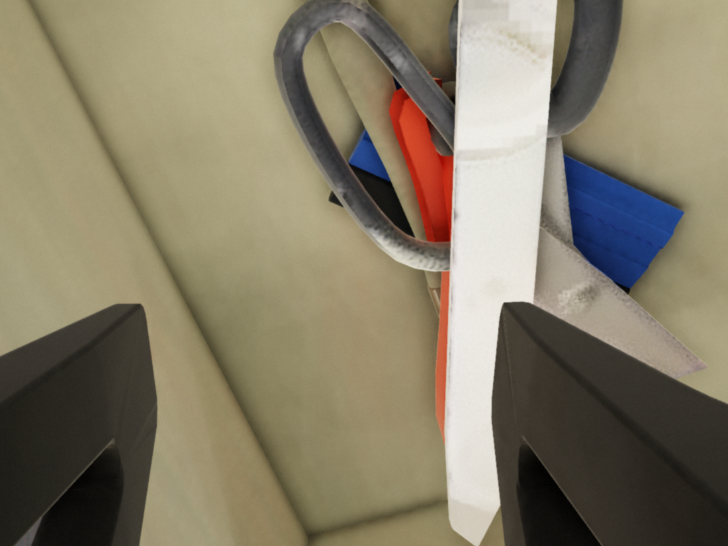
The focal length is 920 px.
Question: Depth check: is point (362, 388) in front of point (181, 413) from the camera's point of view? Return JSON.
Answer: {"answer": false}

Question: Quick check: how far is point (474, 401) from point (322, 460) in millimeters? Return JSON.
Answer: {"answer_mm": 87}

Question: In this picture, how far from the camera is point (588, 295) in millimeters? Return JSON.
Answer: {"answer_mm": 259}

